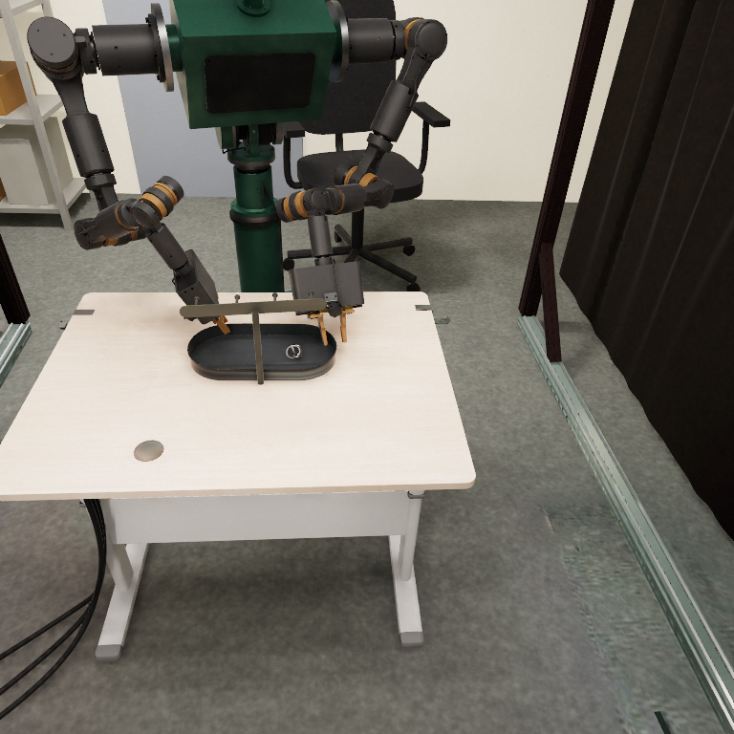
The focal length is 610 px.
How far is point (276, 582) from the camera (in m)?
1.554
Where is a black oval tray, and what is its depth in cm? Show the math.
Location: (229, 361)
Endpoints: (189, 342), (332, 335)
Size in the image = sqrt((332 - 189)^2 + (342 - 335)^2) = 143 px
True size: about 29.5 cm
Depth = focal length * true size / size in the image = 610 * 29.5 / 143 = 125.8 cm
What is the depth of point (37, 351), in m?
2.262
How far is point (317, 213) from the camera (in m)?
1.225
